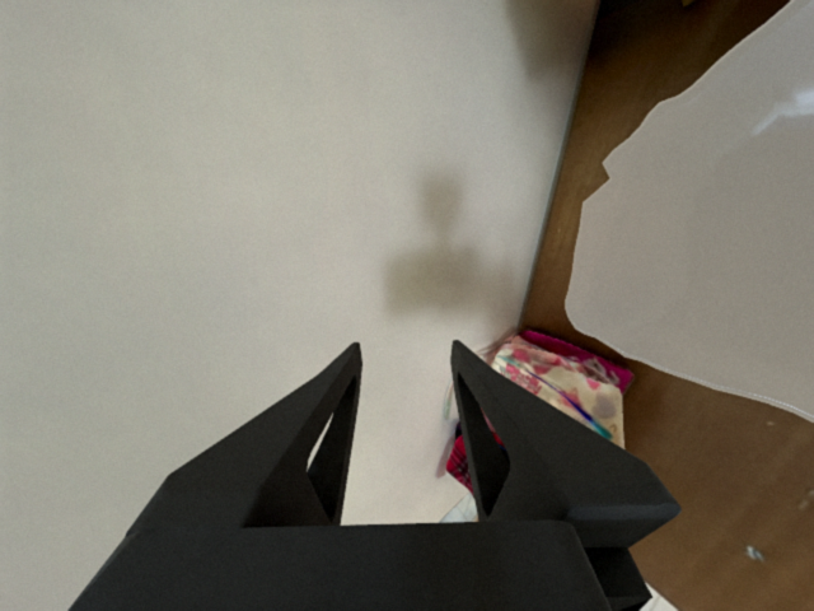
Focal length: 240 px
forward gap from the fingertips along the gripper's axis to the spot at <557, 290>: 30.2 cm
gap fingertips the spot at <570, 390>: 32.9 cm
TCP to the spot at <576, 363> along tool axis: 18.6 cm
the spot at <576, 363> left/right from fingers: 27.5 cm right
